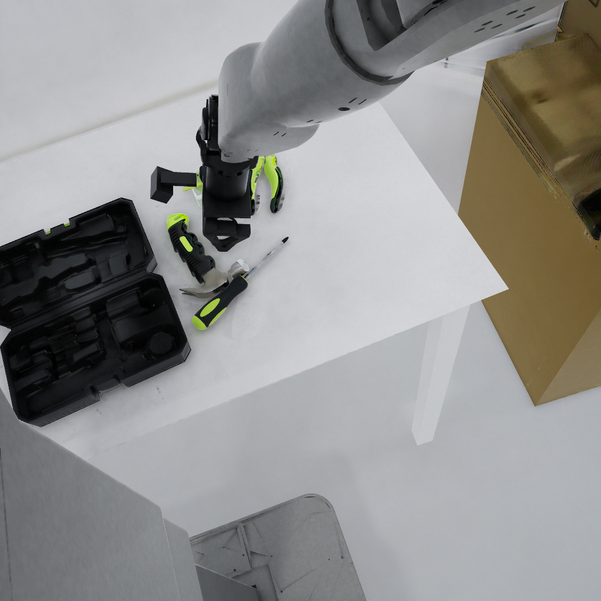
distance from camera to the black tool case at pixel <91, 289>? (in centimeters) Format: JSON
Answer:
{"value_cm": 88.9}
What's farther from the viewpoint: the point at <480, 179> or the point at <587, 289>? Format: JSON
Answer:
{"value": "point at <480, 179>"}
I need to know: is the point at <134, 512> over 100cm from the camera? Format: JSON
Answer:
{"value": false}
Give the depth of the point at <514, 146> relative to the camera. (in centimeters) Format: JSON
Answer:
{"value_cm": 120.1}
How far from the camera would you say the point at <531, 258> is? (in centimeters) Format: JSON
Answer:
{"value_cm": 127.5}
Give the 3D distance separating the point at <134, 512> and the black tool case at pixel <91, 289>. (in centimeters) Format: JSON
Answer:
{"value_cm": 47.3}
Camera-to-point at <303, 66> range? (in centimeters) Format: JSON
Answer:
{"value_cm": 48.4}
The point at <513, 276> is how far from the camera? (in centimeters) Format: JSON
Answer:
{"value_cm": 139.4}
